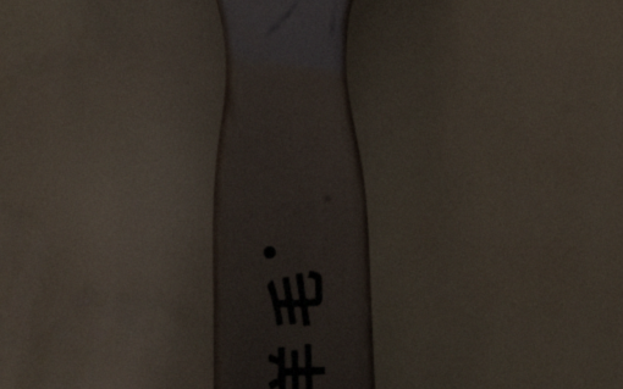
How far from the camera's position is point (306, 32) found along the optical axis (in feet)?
0.383

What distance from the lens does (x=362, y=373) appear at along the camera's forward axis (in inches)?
4.40

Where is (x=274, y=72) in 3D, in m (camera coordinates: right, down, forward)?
(-0.005, -0.018, 0.116)

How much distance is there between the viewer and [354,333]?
4.42 inches

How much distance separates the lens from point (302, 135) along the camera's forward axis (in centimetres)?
11.5

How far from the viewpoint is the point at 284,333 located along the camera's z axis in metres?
0.112

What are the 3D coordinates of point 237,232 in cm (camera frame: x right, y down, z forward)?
(-1.1, 0.5, 11.3)

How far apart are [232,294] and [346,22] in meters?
0.044

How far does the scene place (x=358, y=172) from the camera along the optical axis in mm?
115

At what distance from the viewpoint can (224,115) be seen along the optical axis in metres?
0.116

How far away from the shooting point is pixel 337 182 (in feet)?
0.376

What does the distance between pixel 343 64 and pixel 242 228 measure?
0.029m

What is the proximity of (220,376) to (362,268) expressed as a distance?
1.00 inches

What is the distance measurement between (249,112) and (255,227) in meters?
0.017

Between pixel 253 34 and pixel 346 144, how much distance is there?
0.021m

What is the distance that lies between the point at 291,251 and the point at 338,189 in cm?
1.1

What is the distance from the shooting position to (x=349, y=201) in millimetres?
114

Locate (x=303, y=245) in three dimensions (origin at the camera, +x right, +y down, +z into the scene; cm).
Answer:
(-0.1, 0.7, 11.4)
